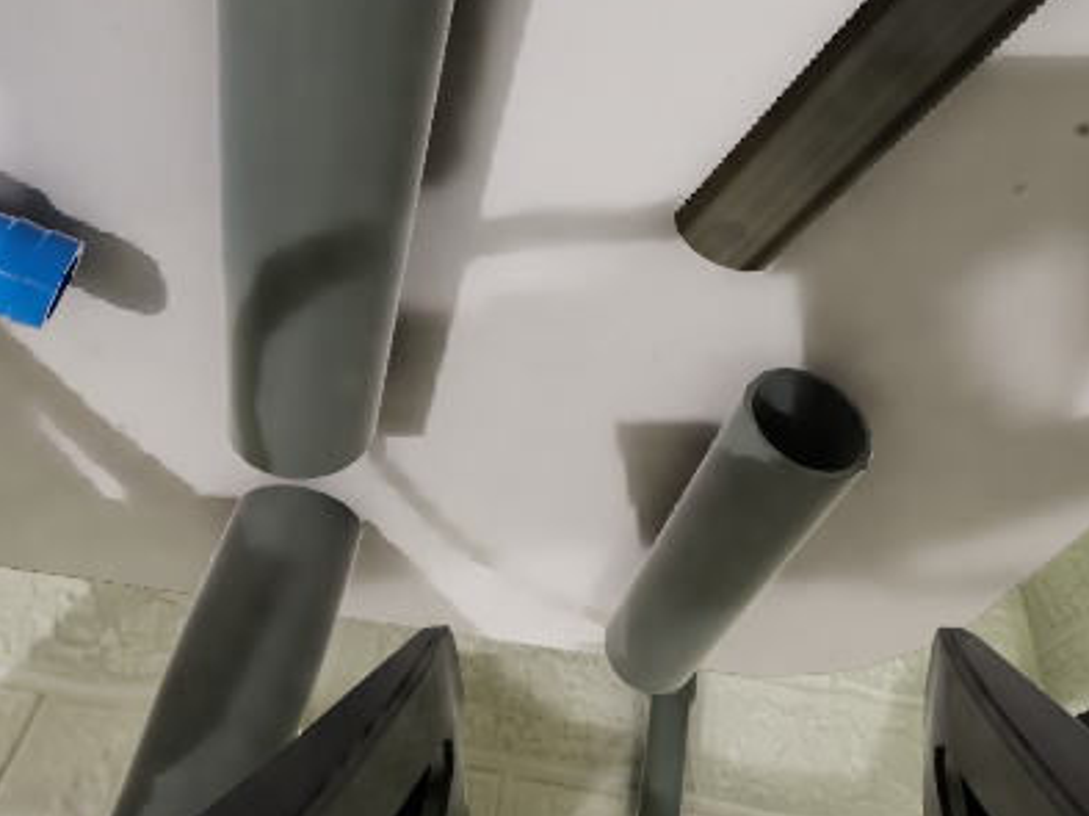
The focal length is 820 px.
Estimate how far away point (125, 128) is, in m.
0.128
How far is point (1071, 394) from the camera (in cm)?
16.7
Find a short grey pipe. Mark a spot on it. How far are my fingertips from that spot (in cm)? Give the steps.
Where the fingertips would meet: pixel (685, 676), depth ≈ 9.5 cm
Short grey pipe: pixel (808, 449), depth ≈ 17.2 cm
Forward = object depth - fingertip depth = 17.2 - 9.5 = 7.7 cm
Right of the fingertips ≈ 2.9 cm
Down from the fingertips ≈ -1.8 cm
Total distance = √(forward² + right² + down²) = √(7.7² + 2.9² + (-1.8)²) = 8.4 cm
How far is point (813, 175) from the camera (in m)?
0.129
